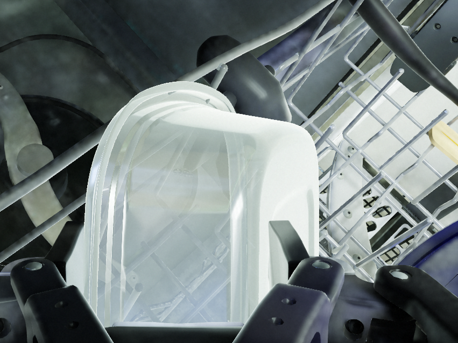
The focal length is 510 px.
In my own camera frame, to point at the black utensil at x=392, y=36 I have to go up.
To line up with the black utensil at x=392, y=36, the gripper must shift right.
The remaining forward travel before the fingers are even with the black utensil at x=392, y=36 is 22.3 centimetres.
